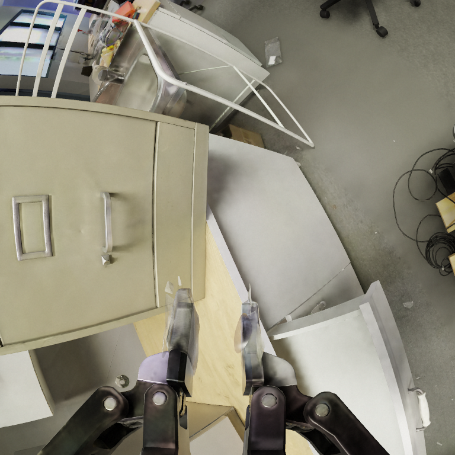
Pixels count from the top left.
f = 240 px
the spot at x=282, y=328 left-right relation to gripper	right
the spot at x=159, y=183 distance along gripper axis	30.0 cm
TCP to the spot at x=282, y=328 along tool axis	19.7 cm
axial distance tip to the spot at x=138, y=163	29.1 cm
